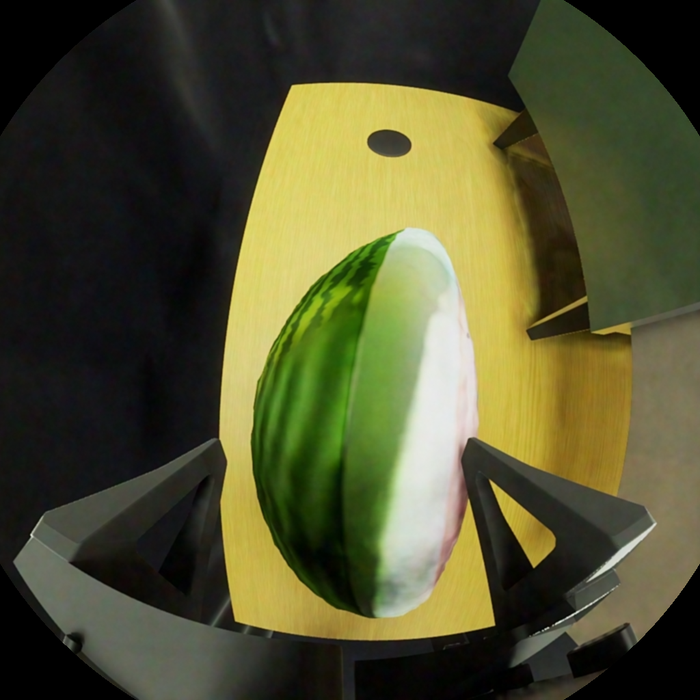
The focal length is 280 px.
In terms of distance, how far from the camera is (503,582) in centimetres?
6.3

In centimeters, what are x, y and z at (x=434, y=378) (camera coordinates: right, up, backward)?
(3.5, -1.2, -11.3)

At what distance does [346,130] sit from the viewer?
304 millimetres

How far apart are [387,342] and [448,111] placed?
438mm

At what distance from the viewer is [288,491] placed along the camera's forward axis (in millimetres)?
119

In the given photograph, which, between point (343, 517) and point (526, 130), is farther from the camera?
point (526, 130)

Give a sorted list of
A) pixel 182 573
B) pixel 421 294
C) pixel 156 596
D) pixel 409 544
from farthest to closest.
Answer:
1. pixel 421 294
2. pixel 409 544
3. pixel 182 573
4. pixel 156 596

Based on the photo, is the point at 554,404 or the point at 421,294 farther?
the point at 554,404

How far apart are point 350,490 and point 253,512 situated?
0.212 m

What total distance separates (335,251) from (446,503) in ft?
0.818

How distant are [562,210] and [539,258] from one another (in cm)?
11.4

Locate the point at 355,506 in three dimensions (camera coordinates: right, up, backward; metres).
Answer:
(0.002, -0.062, -0.101)

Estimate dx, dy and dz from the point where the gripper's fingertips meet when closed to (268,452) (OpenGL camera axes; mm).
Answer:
(-39, -11, -28)

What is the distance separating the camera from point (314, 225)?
285 mm

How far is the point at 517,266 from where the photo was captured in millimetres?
276

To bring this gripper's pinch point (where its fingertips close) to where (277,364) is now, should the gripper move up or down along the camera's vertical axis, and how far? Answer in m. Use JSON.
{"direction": "up", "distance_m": 0.034}

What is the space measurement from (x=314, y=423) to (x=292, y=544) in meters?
0.073

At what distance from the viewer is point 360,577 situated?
10.3 centimetres

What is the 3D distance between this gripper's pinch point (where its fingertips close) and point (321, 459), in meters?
0.010

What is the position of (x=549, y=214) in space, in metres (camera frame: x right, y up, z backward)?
(0.270, 0.184, -0.285)

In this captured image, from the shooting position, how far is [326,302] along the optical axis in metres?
0.149

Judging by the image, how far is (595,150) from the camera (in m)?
0.110

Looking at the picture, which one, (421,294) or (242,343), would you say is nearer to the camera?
(421,294)

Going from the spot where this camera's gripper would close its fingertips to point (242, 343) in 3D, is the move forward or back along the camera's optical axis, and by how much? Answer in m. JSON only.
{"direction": "forward", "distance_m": 0.166}

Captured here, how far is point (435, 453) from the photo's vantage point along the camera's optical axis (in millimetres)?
106

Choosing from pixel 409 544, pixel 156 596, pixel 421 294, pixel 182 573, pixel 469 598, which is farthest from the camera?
pixel 469 598

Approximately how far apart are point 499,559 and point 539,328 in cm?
24.6
